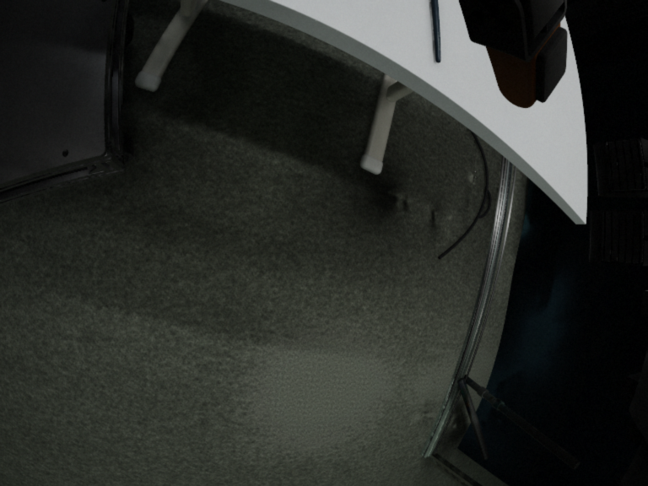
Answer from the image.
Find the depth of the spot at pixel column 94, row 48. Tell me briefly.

Looks like 290 mm.

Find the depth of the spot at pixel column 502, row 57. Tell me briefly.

Looks like 74 mm.

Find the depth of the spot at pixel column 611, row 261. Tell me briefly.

Looks like 89 mm.

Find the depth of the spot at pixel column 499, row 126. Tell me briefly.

Looks like 256 mm.

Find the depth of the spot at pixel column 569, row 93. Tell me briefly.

Looks like 351 mm.

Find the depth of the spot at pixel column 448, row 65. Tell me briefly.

Looks like 226 mm.

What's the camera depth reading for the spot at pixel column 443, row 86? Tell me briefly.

223 mm, roughly.

